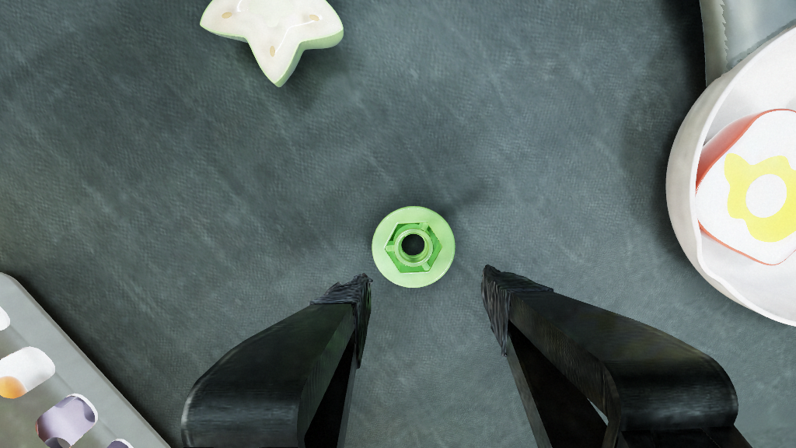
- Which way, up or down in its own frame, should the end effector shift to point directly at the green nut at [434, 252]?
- down
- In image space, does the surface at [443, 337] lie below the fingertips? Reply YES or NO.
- YES
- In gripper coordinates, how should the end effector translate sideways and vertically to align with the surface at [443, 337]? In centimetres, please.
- 1.1 cm to the right / 5.1 cm down
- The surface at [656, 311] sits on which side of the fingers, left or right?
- right
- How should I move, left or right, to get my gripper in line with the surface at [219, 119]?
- left
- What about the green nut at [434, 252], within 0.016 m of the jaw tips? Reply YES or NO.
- NO
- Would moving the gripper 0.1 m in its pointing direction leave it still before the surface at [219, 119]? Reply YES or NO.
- NO
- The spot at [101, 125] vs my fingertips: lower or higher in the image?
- higher
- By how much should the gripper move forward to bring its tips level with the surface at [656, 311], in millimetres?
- 29 mm
